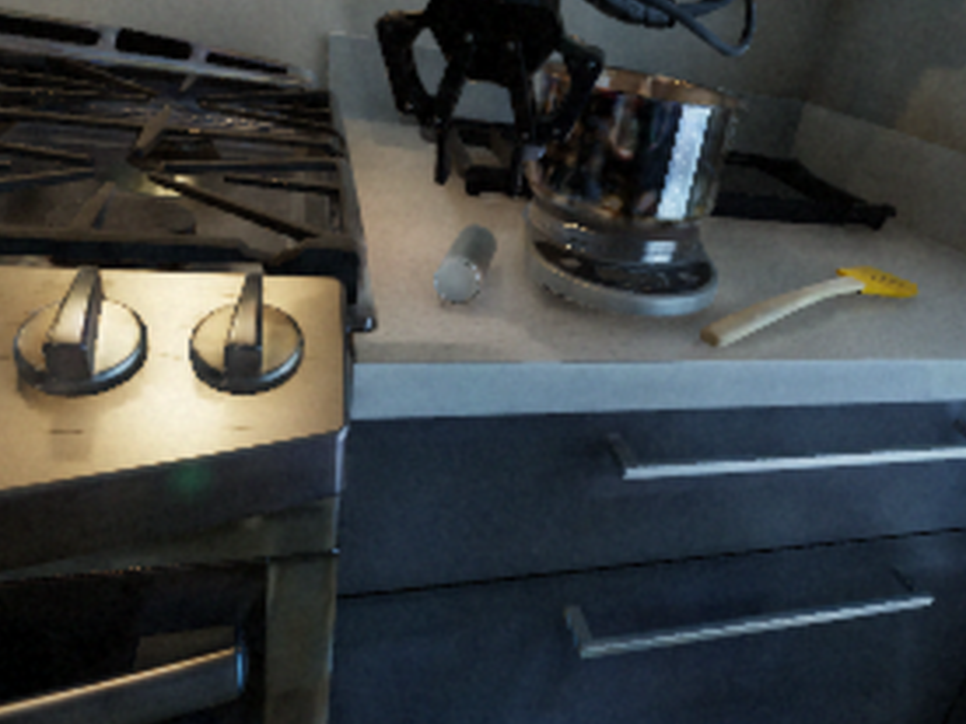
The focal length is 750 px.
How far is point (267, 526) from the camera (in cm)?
38.9
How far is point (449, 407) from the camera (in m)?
0.440
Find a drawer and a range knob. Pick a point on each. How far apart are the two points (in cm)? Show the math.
Drawer: at (453, 662), depth ≈ 56.9 cm
Range knob: at (75, 362), depth ≈ 31.1 cm
Offset across the image ≈ 28.1 cm
Depth offset = 56.9 - 31.1 = 25.8 cm
Straight-line distance = √(offset across the image² + depth offset²) = √(28.1² + 25.8²) = 38.1 cm
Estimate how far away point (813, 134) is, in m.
1.139
